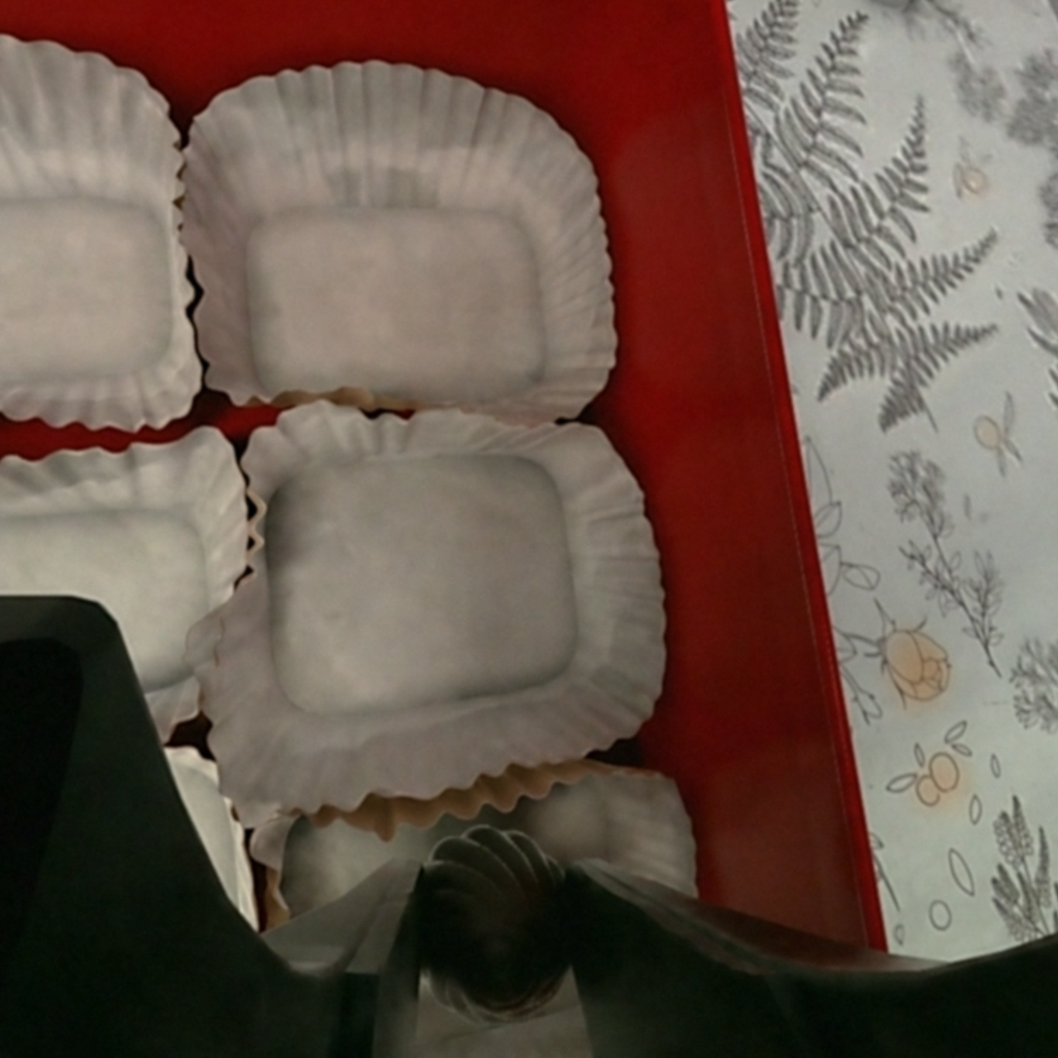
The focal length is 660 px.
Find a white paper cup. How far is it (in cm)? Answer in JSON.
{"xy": [433, 296], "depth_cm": 14.9}
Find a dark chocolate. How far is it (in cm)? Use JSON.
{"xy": [521, 911], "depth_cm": 10.0}
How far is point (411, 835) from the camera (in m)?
0.13
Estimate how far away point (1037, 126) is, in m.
0.19
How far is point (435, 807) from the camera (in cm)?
11.1
